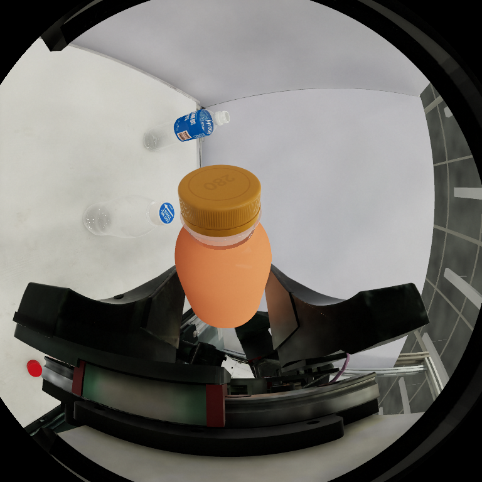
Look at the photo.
<question>Looking at the orange brown bottle cap at (224, 189), how wide is it (metres)?</question>
<answer>0.036m</answer>
<question>Estimate depth: the orange bottle at (230, 292). Answer in metres.</question>
<answer>0.105m</answer>
<question>Please give distance of the clear bottle at (194, 123) from the orange bottle at (230, 292). Answer in metres.</question>
<answer>0.365m</answer>
<question>I need to know which of the orange brown bottle cap at (224, 189) and the clear bottle at (194, 123) is farther from the camera.</question>
<answer>the clear bottle</answer>
